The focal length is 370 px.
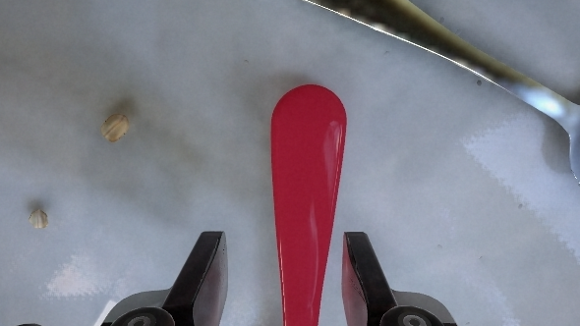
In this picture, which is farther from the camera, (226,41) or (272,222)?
(272,222)

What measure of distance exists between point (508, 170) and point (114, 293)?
15.0 cm

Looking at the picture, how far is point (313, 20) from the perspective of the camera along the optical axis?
0.333ft

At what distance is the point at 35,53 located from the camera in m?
0.109

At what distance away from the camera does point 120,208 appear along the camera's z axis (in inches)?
5.14

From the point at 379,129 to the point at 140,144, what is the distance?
76 mm

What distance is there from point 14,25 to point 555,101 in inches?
5.96

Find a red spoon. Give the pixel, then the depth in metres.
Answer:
[321, 130], 0.105 metres

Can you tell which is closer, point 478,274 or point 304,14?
point 304,14

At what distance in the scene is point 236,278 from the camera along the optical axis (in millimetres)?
142

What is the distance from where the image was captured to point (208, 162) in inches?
4.77

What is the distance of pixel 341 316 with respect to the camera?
149 mm

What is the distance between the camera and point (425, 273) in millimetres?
139

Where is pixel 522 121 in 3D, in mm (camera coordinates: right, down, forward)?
(71, -13, 113)

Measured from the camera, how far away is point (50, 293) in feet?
0.493

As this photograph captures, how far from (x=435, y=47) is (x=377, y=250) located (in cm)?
7.3

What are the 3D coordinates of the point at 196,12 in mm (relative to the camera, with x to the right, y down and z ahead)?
(-26, -42, 102)
